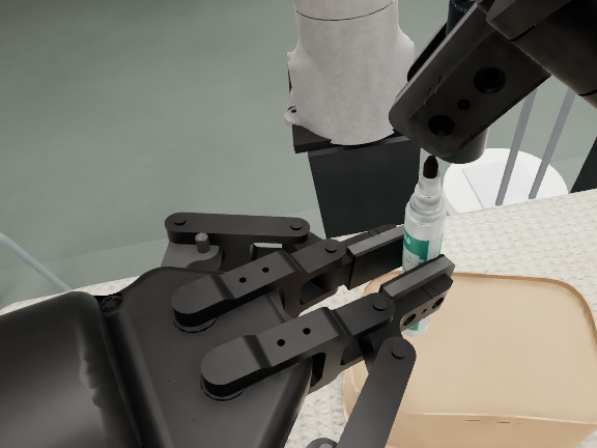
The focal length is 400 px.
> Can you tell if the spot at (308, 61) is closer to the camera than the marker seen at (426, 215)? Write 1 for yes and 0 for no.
0
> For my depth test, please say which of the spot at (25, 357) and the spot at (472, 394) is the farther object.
The spot at (472, 394) is further away.
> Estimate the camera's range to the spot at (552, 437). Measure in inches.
It's 8.5 inches away.
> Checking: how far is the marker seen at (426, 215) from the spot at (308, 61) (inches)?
It comes to 13.6 inches.
